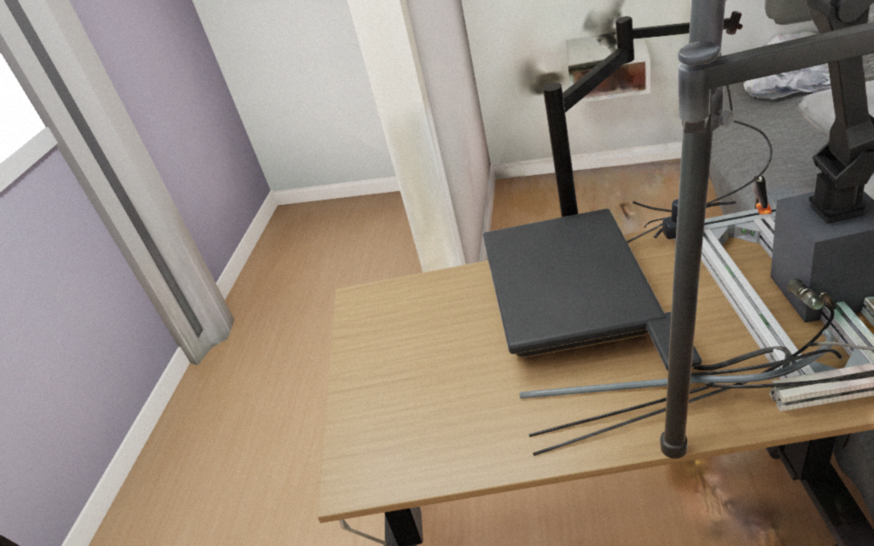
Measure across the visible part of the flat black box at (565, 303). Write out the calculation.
True size ≈ 28.8 cm
Opposite edges: (501, 316), (651, 286)
Apparent size = √((651 − 501)² + (316 − 286)²) = 153 px
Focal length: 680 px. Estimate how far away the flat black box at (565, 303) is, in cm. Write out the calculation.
Distance = focal length × true size ÷ apparent size = 680 × 28.8 ÷ 153 = 128.0 cm
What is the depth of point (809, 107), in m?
1.900
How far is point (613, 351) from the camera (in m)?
1.283
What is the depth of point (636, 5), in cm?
280.0
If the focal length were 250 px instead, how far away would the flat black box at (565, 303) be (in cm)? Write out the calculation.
Distance = focal length × true size ÷ apparent size = 250 × 28.8 ÷ 153 = 47.1 cm
